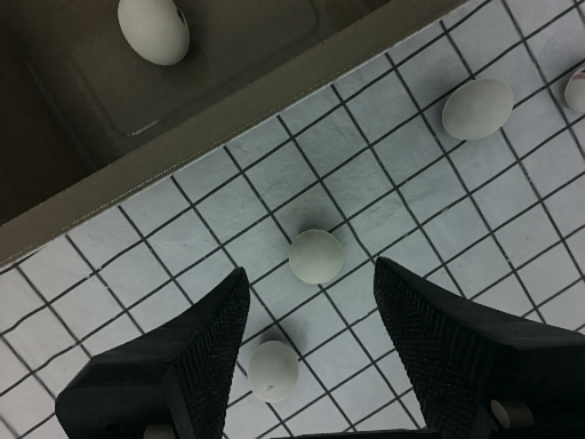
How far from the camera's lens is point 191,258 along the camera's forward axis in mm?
186

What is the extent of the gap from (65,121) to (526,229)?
0.375 meters

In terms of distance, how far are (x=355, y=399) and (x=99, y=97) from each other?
0.319m

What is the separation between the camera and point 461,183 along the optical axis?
0.615 ft

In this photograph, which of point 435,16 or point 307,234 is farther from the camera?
point 307,234

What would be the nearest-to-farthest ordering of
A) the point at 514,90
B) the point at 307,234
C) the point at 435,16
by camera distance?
1. the point at 435,16
2. the point at 307,234
3. the point at 514,90

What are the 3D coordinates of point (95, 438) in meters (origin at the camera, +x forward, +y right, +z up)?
(0.050, -0.043, -0.048)

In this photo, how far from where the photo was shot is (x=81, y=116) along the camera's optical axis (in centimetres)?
17.3

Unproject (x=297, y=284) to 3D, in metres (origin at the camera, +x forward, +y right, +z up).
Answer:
(0.191, 0.004, -0.054)

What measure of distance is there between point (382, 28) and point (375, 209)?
0.123 metres

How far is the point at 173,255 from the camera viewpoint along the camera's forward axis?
186 millimetres

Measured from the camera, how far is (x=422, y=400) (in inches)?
2.99

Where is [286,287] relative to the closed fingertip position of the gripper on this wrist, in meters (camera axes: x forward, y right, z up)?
(0.072, -0.014, -0.026)

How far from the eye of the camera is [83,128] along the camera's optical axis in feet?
0.570

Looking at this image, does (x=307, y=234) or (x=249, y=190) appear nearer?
(x=307, y=234)

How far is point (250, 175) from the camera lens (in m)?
0.183

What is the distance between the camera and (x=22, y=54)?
0.167 m

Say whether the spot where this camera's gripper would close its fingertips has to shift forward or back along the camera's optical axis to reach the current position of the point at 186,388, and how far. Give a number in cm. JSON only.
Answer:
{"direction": "back", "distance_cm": 6.4}

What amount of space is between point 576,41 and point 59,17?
1.277 feet

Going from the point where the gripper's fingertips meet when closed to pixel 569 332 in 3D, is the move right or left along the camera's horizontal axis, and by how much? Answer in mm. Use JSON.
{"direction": "right", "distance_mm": 52}

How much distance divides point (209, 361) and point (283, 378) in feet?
0.377

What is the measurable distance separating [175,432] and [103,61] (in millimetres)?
231

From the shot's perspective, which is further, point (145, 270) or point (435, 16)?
point (145, 270)

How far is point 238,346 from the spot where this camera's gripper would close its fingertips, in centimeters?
4.5

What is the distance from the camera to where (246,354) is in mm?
195

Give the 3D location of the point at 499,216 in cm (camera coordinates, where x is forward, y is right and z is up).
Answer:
(19.1, 17.2, 0.2)

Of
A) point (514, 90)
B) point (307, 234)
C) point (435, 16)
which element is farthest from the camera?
point (514, 90)
